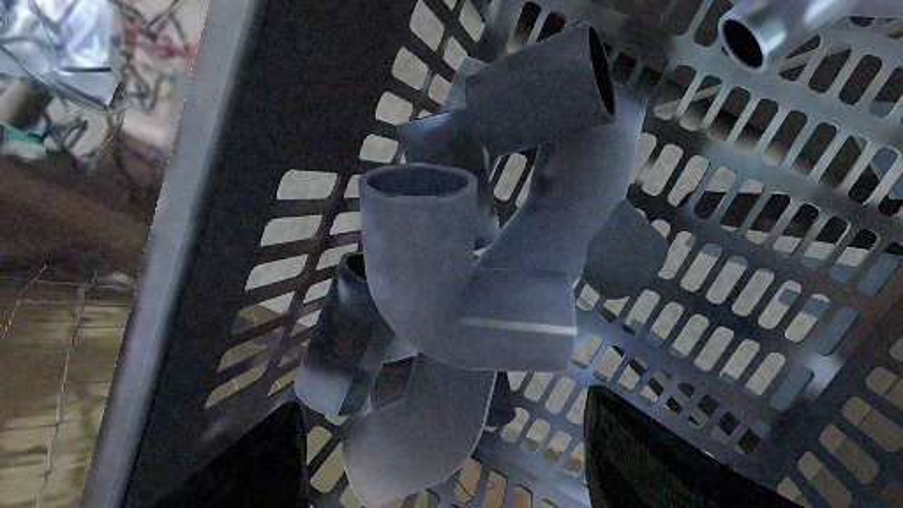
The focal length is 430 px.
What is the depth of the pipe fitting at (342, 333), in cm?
22.1
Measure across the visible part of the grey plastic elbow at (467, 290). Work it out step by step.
Physical span ≈ 8.3 cm
Edge pixels: (467, 171), (467, 368)
Span in pixels = 368 - 171 = 197 px
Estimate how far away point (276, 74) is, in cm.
12.4
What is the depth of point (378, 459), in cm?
20.8
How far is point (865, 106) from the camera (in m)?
0.22
